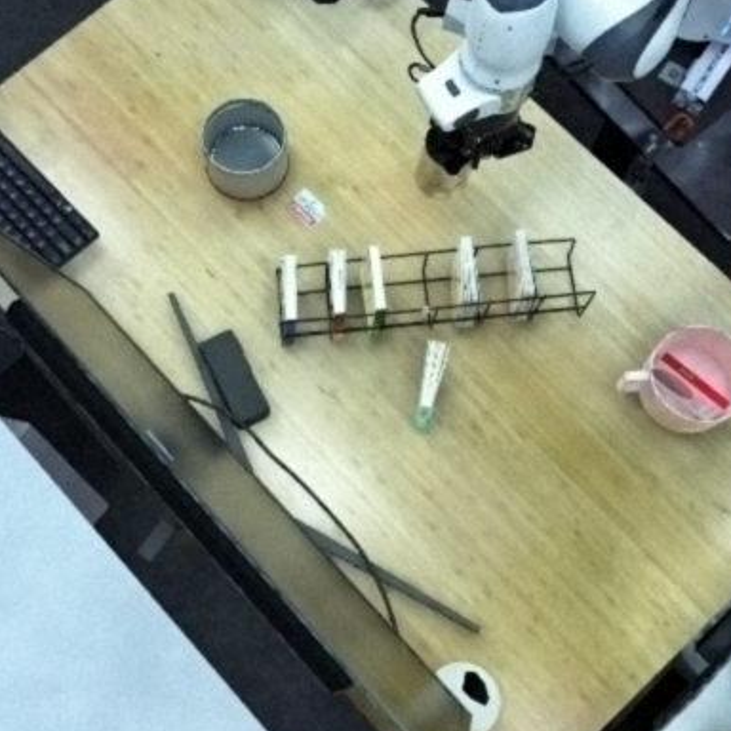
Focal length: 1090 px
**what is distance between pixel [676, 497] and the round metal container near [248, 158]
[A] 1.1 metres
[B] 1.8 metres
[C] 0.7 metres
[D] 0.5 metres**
[C] 0.7 metres

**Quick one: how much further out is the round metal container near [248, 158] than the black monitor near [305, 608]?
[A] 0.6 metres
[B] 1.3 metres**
[A] 0.6 metres

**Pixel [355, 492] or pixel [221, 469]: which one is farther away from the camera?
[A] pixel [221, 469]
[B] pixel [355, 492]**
[B] pixel [355, 492]

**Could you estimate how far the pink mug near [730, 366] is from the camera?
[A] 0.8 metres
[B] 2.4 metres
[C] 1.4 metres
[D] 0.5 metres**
[C] 1.4 metres

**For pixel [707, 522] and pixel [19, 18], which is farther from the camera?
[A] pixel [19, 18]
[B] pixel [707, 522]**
[A] pixel [19, 18]

